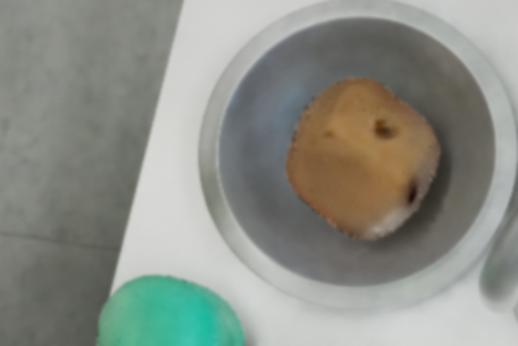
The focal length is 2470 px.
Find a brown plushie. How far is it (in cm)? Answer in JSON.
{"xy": [374, 156], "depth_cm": 127.1}
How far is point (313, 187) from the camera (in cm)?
128.2
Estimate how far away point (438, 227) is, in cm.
130.6
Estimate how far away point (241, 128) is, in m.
1.303
